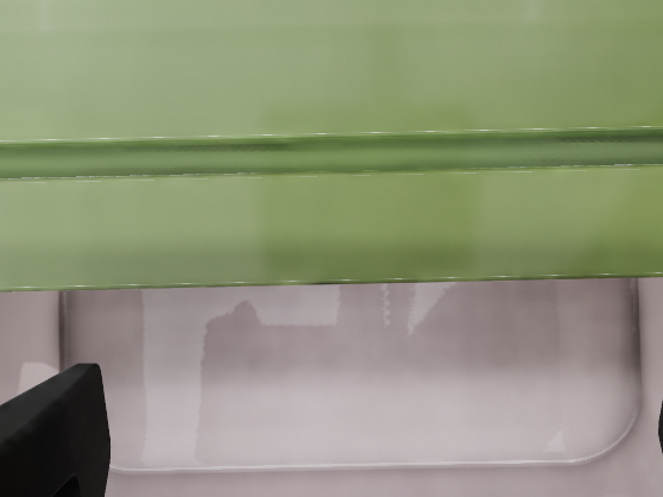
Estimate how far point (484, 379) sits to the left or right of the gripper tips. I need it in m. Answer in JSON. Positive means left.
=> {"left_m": -0.025}
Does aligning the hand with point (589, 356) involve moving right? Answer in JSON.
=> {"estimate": true}
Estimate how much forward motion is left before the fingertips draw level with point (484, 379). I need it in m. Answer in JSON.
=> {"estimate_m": 0.075}
